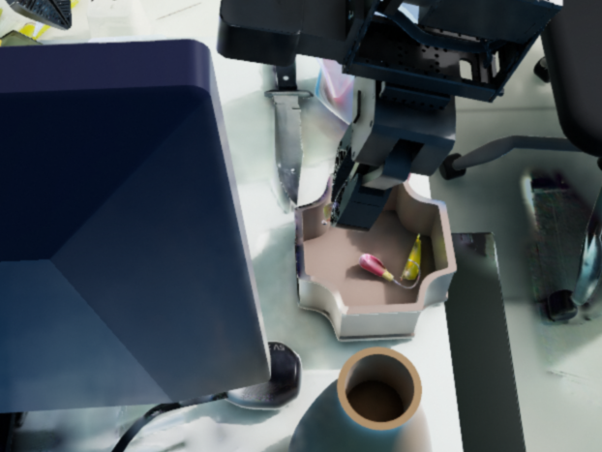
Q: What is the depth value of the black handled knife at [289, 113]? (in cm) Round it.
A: 75 cm.
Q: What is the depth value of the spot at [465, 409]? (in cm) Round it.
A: 95 cm.
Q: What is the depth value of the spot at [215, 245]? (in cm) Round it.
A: 30 cm.
